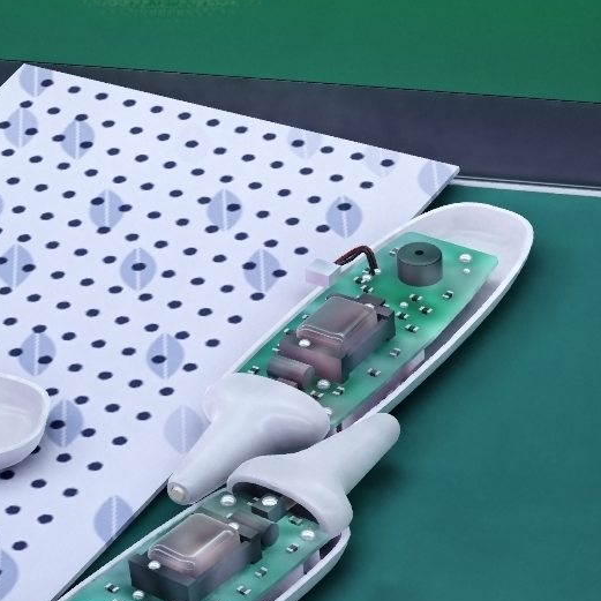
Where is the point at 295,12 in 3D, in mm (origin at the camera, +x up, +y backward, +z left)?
(70, -871, 1)

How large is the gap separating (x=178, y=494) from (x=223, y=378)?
0.110ft

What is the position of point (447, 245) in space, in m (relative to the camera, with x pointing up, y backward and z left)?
(0.012, -0.753, -0.031)

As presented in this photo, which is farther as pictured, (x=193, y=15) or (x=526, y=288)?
(x=193, y=15)

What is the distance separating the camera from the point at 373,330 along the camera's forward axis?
28.29 inches

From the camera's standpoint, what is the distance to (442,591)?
667 mm

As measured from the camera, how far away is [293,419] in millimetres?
695

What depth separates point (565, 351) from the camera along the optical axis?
73.2 cm

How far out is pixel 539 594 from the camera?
26.13 inches

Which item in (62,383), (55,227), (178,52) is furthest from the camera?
(178,52)

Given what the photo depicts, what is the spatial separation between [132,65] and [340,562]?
0.21m

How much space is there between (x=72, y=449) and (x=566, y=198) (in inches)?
5.34

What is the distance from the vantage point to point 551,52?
2.760ft

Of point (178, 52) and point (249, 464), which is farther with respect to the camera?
point (178, 52)

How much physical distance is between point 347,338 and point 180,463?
42mm

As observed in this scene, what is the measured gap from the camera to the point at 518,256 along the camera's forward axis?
758 mm

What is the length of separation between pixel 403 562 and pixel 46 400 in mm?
85

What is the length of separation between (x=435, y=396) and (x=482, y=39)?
15.2cm

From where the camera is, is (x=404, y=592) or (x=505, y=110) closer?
(x=404, y=592)

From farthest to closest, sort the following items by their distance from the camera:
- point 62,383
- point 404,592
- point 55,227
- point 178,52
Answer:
1. point 178,52
2. point 55,227
3. point 62,383
4. point 404,592

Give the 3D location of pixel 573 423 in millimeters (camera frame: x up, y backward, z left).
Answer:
(-24, -710, -54)

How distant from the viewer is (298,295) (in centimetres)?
75.3

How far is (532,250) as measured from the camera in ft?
2.52
